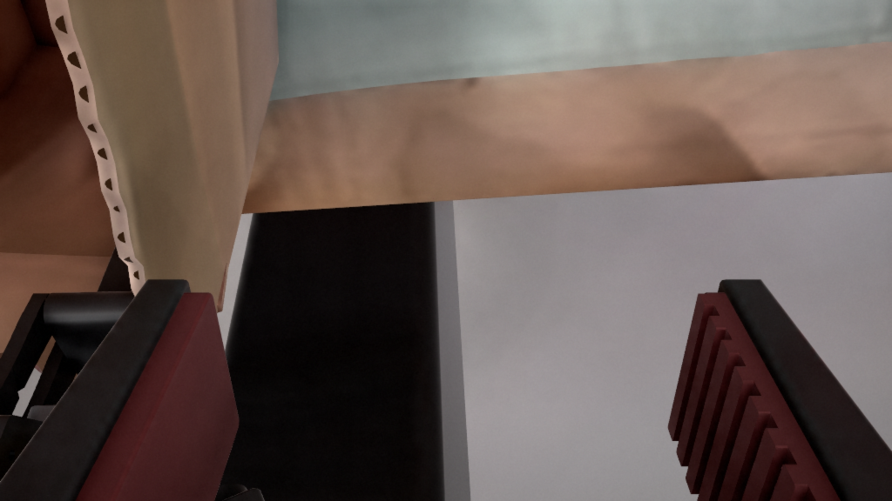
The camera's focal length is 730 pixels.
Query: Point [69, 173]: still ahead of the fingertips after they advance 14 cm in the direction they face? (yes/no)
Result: Yes
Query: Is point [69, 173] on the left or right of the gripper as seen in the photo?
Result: Left
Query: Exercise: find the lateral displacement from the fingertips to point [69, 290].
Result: Left by 12.7 cm
